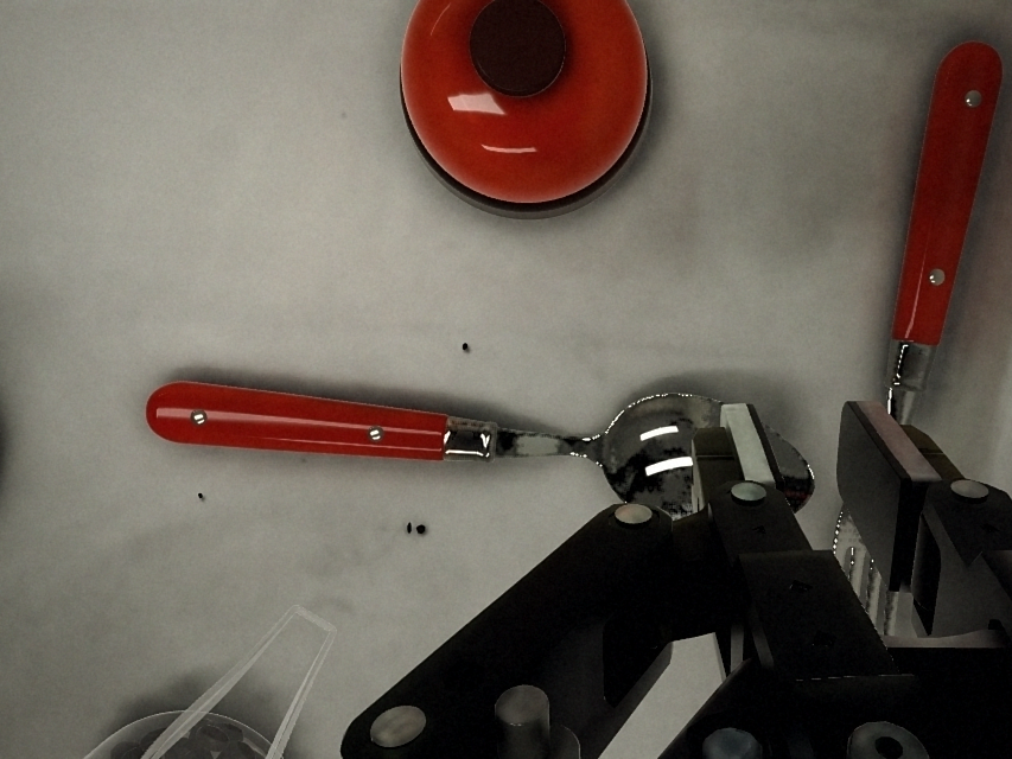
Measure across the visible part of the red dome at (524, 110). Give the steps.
Physical size ≈ 6.7 cm
Opposite edges: (402, 110), (651, 110)
Apparent size = 651 − 402 = 249 px
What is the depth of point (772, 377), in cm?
24.0
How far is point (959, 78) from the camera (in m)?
0.221
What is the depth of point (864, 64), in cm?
23.0
